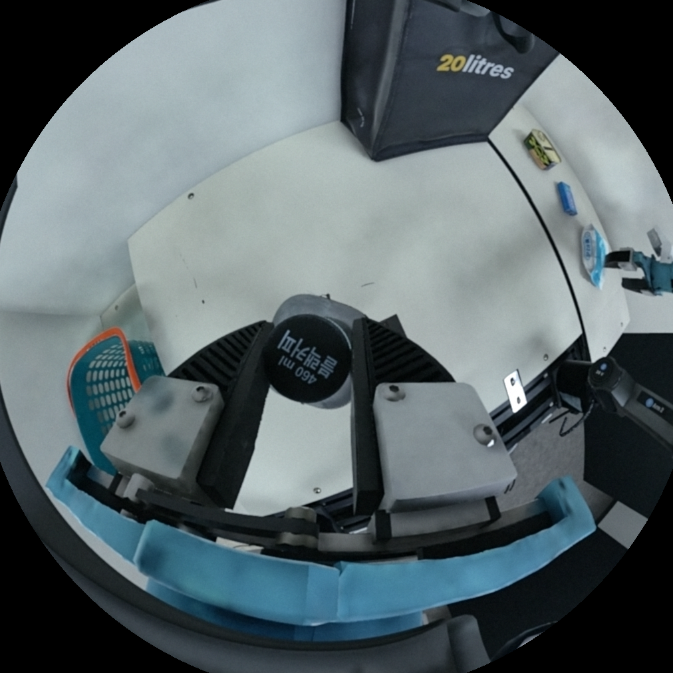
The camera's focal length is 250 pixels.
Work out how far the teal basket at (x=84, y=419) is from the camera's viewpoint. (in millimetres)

about 311 millimetres

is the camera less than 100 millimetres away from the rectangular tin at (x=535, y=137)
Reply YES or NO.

NO

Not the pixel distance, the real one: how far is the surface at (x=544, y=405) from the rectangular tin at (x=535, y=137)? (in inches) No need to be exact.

about 23 inches

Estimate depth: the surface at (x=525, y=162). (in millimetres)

about 347 millimetres

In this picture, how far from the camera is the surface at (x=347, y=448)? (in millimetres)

about 353 millimetres

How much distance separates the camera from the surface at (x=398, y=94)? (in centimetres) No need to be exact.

about 20 centimetres

